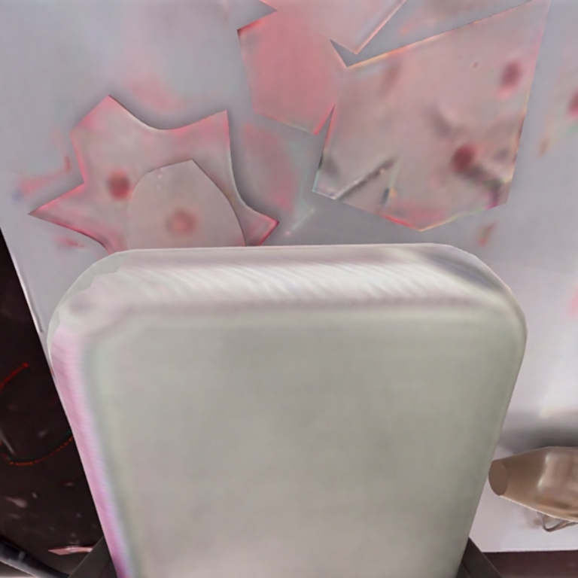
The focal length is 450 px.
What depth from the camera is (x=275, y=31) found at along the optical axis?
11.1 cm

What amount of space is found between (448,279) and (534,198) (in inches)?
3.60

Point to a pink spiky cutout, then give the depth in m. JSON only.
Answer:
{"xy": [201, 200], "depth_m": 0.130}

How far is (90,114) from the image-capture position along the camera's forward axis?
12.0 cm

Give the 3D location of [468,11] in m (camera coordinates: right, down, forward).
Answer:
(0.043, -0.066, 0.108)

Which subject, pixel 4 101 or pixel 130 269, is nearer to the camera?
pixel 130 269

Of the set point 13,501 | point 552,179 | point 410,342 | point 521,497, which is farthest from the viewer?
point 13,501

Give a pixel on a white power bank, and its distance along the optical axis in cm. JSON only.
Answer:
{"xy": [233, 461], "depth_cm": 7.3}

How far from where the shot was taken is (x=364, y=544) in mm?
82

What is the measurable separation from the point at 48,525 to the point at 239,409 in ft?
0.610

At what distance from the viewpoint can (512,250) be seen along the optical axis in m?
0.141

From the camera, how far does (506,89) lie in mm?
117

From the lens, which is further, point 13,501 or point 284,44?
point 13,501

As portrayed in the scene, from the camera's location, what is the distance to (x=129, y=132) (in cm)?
12.2

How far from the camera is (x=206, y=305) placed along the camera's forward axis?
0.200 ft

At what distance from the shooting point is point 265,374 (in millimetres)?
64

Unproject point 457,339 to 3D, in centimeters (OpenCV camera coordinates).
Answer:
(2.3, 0.7, 6.1)

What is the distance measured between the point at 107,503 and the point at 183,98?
9.7 centimetres

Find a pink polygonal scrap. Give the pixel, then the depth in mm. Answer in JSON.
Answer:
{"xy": [309, 86], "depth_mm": 117}

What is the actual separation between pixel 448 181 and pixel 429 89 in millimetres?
26
